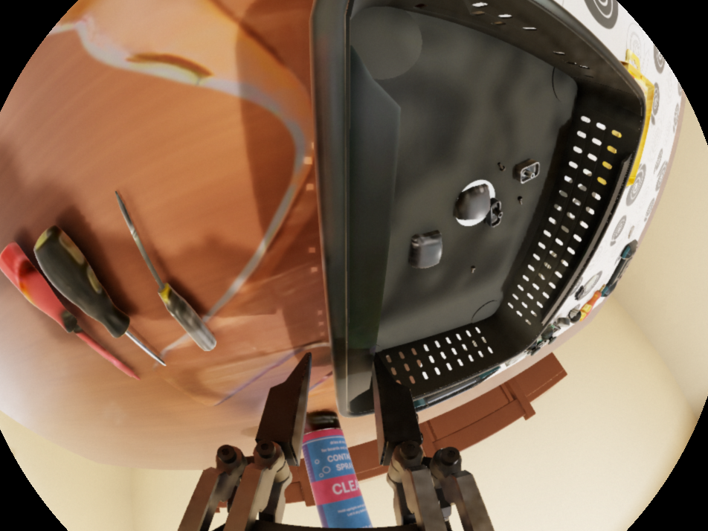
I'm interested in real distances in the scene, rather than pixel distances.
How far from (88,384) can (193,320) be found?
20.1 centimetres

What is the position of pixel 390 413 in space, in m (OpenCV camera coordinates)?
(0.014, 0.055, 0.086)

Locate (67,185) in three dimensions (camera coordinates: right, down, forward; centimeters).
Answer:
(-13.6, -4.0, 6.7)

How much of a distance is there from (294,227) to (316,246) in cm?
1.6

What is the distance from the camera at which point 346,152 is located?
57 millimetres

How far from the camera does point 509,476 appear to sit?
1.079 metres

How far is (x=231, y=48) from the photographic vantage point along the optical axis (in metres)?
0.067

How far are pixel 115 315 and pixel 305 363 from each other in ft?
0.386

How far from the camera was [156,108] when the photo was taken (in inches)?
2.74

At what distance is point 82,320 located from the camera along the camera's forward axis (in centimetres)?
11.0

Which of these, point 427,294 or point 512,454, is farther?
point 512,454

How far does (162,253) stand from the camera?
0.359 feet

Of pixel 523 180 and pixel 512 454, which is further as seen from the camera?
pixel 512 454

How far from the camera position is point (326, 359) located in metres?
0.209

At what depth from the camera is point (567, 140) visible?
5.02 inches

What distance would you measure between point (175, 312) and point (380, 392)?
0.114 m

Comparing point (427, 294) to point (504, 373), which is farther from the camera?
point (504, 373)
